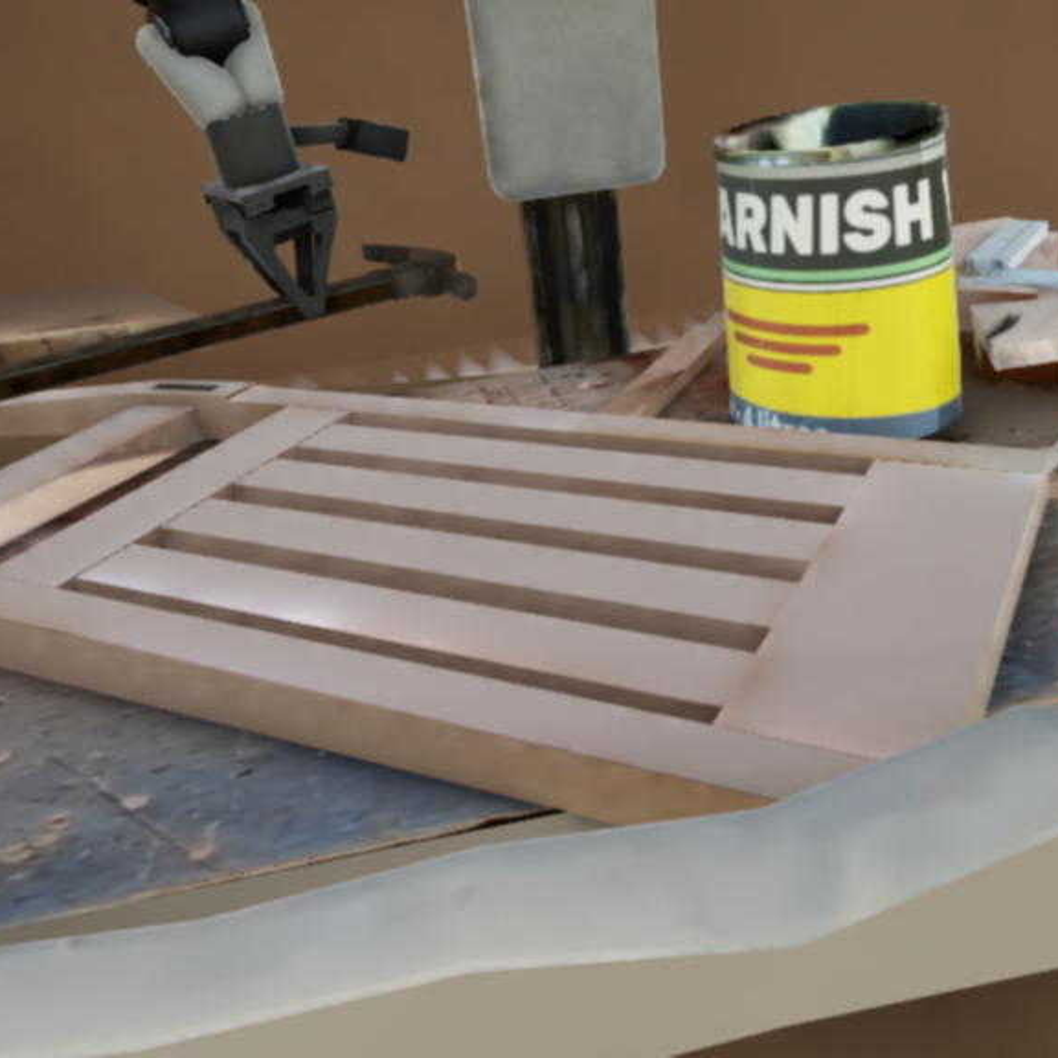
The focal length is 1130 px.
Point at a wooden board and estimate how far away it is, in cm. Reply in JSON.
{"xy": [965, 291], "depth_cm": 80.8}
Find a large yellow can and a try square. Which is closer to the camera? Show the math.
Large yellow can: pixel (840, 298), depth ~ 73.7 cm
Try square: pixel (1011, 252), depth ~ 85.6 cm
Depths: 73.7 < 85.6
Answer: large yellow can
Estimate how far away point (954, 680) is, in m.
0.468
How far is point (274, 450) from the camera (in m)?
0.791
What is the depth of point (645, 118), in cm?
105.9
